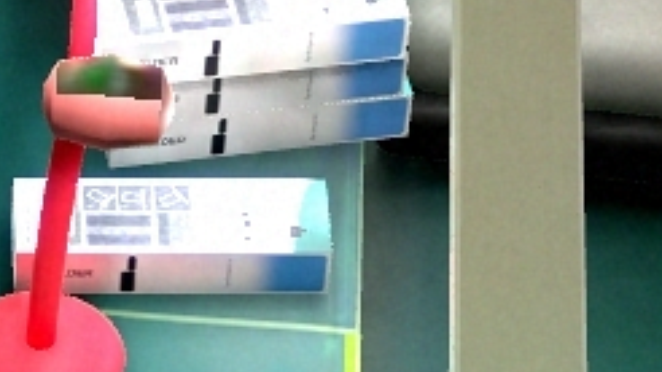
How far off is the surface at <353, 122> from the surface at <477, 308>? Use a full sentence. Answer: The surface at <477, 308> and the surface at <353, 122> sit about 4.9 feet from each other.
Give the depth of the surface at <477, 308> relative to the camera. Use a full sentence. Answer: The surface at <477, 308> has a depth from the camera of 6.3 feet.
Give me the depth of the surface at <353, 122>. Use a full sentence. Answer: In this image, the depth of the surface at <353, 122> is roughly 11.2 feet.
What distance is the surface at <219, 243> from the camera at? Use a full sentence. Answer: The distance from the camera to the surface at <219, 243> comes out to 10.8 feet.
What distance is the surface at <378, 52> from the camera at? Use a full sentence. Answer: The depth at the surface at <378, 52> is 11.0 feet.
